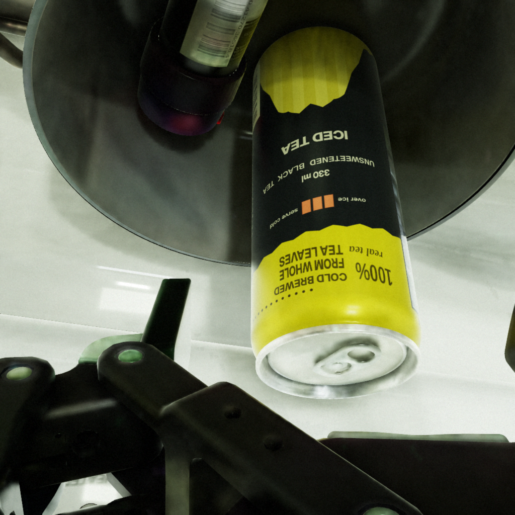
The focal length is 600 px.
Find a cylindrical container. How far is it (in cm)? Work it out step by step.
Pixel: (182, 84)
Opposite edges: (146, 42), (243, 73)
Size in the image = sqrt((243 - 146)^2 + (73 - 42)^2) = 102 px
Real size: about 4.0 cm
Depth = focal length * real size / size in the image = 600 * 4.0 / 102 = 23.5 cm
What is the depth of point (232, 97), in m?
0.251
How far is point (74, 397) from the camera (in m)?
0.106
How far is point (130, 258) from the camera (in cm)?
29.5
